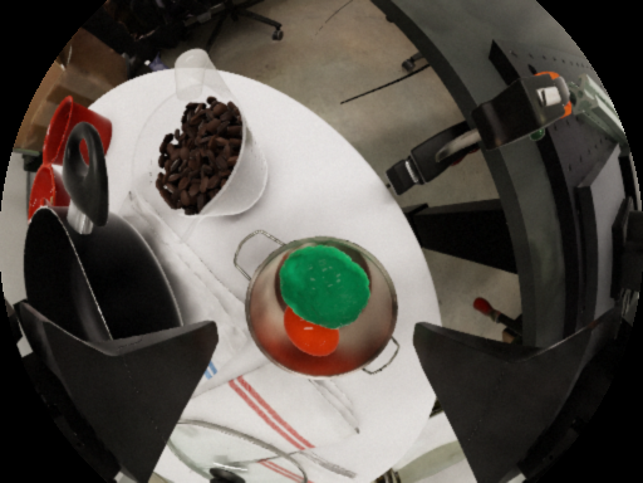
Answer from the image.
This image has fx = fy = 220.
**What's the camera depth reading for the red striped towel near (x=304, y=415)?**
That's 196 mm.

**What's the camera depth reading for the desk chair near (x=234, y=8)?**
That's 640 mm.

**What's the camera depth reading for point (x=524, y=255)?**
That's 88 mm.

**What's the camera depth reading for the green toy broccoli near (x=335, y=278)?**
That's 114 mm.

